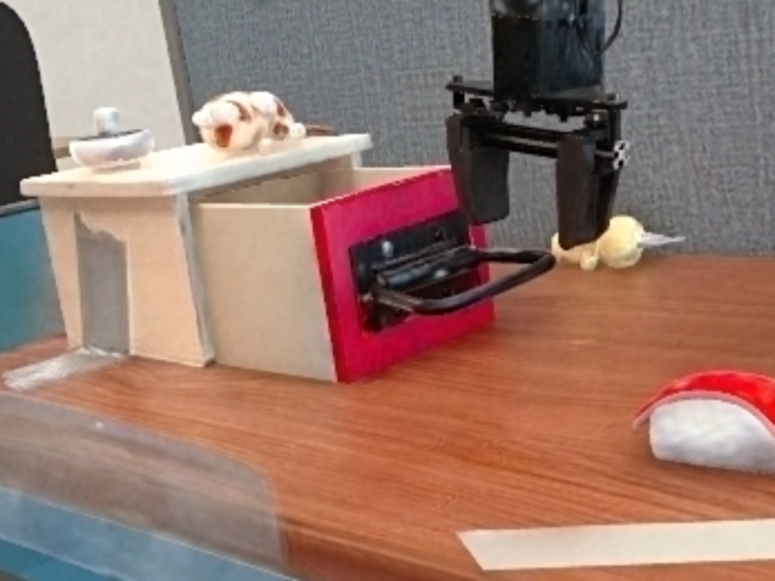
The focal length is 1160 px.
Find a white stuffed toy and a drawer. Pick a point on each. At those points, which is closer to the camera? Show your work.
White stuffed toy: at (237, 128), depth ≈ 65.8 cm
Drawer: at (385, 267), depth ≈ 56.9 cm
Compare the depths: 56.9 < 65.8
Closer to the camera: drawer
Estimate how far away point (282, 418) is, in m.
0.527
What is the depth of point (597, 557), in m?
0.361
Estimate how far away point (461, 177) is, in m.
0.538
